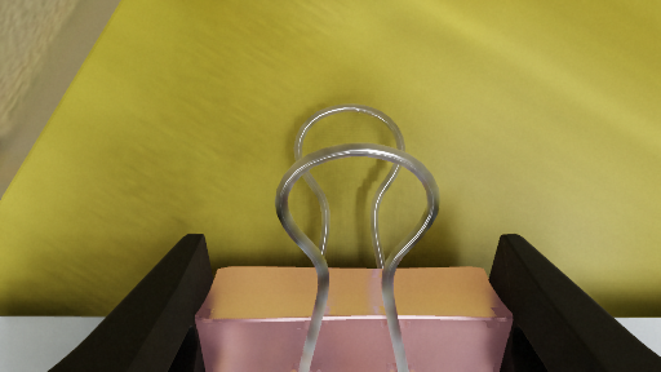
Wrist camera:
farther target (pixel (x=101, y=93), the pink binder clip @ (x=332, y=302))	pixel (x=101, y=93)
camera depth of pixel (x=35, y=335) (cm)	10.8
distance from camera to pixel (x=168, y=35) (cm)	12.2
